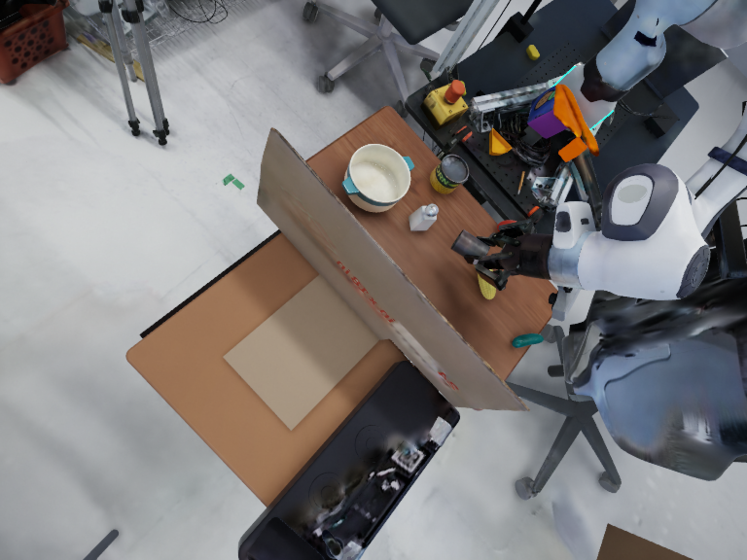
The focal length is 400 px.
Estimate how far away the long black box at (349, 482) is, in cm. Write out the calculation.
Physical span ≈ 18.3 cm
Edge pixels: (315, 453), (389, 518)
Span in the image = √((389 − 315)² + (518 − 453)²) = 98 px
Depth = focal length × physical span / span in the image = 400 × 18.3 / 98 = 74.7 cm
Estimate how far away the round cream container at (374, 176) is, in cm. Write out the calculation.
Physical span ≈ 13.3 cm
Edge pixels: (362, 208), (391, 148)
Span in the image = √((391 − 362)² + (208 − 148)²) = 67 px
Depth = focal length × physical span / span in the image = 400 × 13.3 / 67 = 79.4 cm
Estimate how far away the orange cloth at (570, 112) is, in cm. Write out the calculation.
Physical span ≈ 16.0 cm
Edge pixels: (566, 86), (579, 154)
Span in the image = √((579 − 566)² + (154 − 86)²) = 69 px
Depth = focal length × physical span / span in the image = 400 × 16.0 / 69 = 92.8 cm
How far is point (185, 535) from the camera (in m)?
1.198
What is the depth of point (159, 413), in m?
1.256
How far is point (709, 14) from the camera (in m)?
0.735
